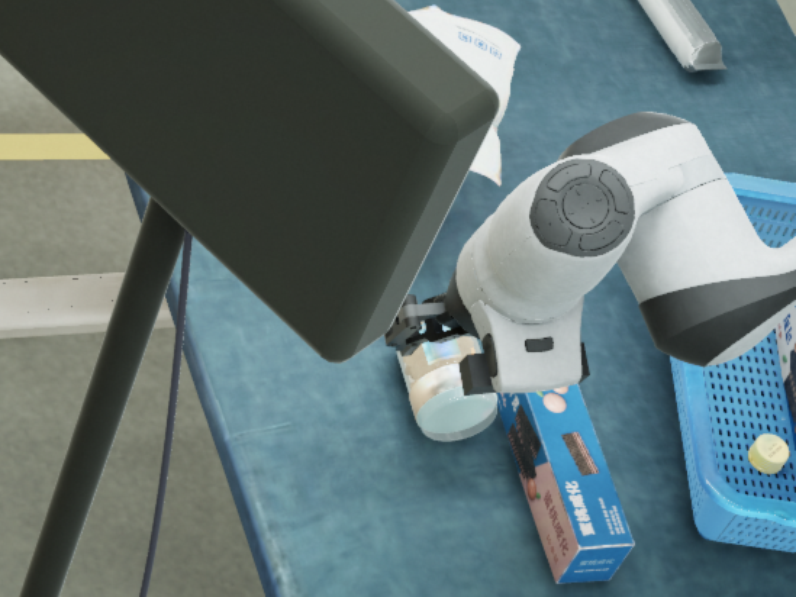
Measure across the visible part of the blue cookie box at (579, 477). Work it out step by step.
Actual size ≈ 7.1 cm
Edges: (526, 495), (608, 468)
Size in the image = sqrt((608 - 526)^2 + (495 - 468)^2) = 86 px
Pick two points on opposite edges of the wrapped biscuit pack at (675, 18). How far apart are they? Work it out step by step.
Actual size ≈ 4.0 cm
Edges: (658, 30), (694, 6)
Size in the image = sqrt((694 - 658)^2 + (30 - 6)^2) = 43 px
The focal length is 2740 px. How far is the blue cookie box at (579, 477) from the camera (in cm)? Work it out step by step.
Distance from the camera = focal length * actual size / size in the image = 2740 * 7.1 / 86 = 226.2 cm
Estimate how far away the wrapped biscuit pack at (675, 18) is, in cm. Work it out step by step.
Distance from the camera = focal length * actual size / size in the image = 2740 * 4.0 / 43 = 254.9 cm
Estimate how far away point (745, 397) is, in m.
2.33
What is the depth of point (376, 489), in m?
2.17
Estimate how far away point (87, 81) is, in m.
1.13
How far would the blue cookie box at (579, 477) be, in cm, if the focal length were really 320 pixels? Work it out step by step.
Distance from the camera = focal length * actual size / size in the image = 320 * 7.1 / 86 = 26.4 cm
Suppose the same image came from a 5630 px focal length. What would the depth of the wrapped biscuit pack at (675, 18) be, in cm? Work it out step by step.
Distance from the camera = focal length * actual size / size in the image = 5630 * 4.0 / 43 = 523.7 cm
